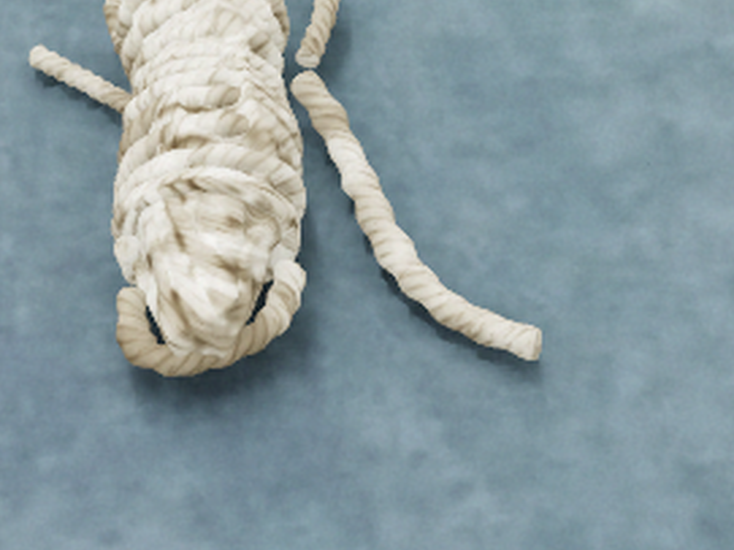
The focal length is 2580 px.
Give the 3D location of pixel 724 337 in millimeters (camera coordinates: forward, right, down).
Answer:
(647, 89, 15)

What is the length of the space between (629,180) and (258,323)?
0.416ft

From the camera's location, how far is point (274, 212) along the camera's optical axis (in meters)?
0.621

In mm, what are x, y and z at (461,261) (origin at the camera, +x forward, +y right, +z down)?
(660, 24, -3)

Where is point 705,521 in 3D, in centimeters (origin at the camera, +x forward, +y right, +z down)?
(60.2, 7.8, 5.7)

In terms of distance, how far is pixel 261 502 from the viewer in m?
0.595

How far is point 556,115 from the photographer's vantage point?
705mm

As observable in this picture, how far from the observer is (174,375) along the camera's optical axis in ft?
1.985

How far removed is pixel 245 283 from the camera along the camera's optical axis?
608 mm

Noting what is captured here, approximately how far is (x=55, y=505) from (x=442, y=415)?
0.096m

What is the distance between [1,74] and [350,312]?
0.128 meters

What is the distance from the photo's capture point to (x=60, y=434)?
23.83 inches

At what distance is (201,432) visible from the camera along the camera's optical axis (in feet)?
2.000

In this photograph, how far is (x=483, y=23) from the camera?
0.732 m

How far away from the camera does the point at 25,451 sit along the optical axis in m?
0.601
